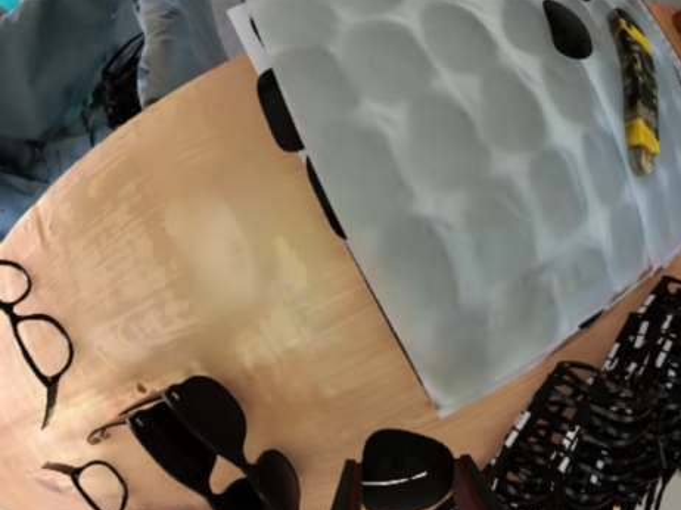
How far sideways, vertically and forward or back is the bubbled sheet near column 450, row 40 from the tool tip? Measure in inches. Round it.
1 inch to the right, 9 inches up and 1 inch forward

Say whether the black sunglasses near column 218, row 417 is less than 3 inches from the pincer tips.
no

